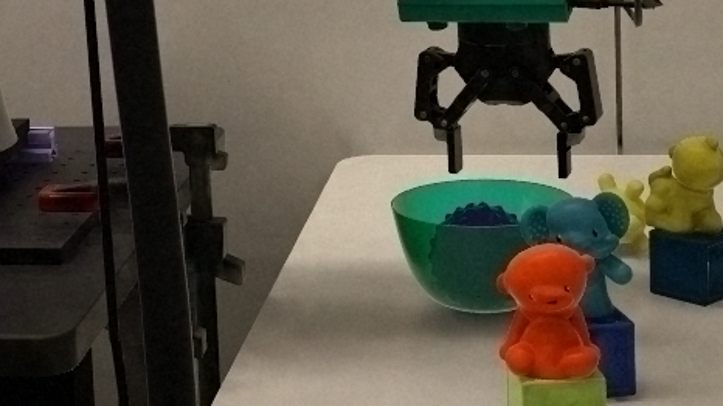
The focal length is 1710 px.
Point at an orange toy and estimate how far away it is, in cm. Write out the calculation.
Position in the image: (556, 350)
Edges: (545, 244), (551, 379)
Size in pixels = √((551 - 545)² + (379 - 244)²) = 135 px
True size ≈ 8.5 cm
Distance from the camera = focal length · true size / size in pixels = 1710 · 8.5 / 135 = 107.7 cm
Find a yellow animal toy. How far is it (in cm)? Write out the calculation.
Position in the image: (697, 172)
Edges: (681, 233), (690, 138)
Size in pixels = √((690 - 681)² + (233 - 138)²) = 95 px
True size ≈ 8.1 cm
Distance from the camera = focal length · true size / size in pixels = 1710 · 8.1 / 95 = 145.8 cm
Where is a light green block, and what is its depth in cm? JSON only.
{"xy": [568, 405], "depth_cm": 109.4}
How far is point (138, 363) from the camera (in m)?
1.264
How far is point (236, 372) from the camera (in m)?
1.286
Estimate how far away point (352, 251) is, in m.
1.587
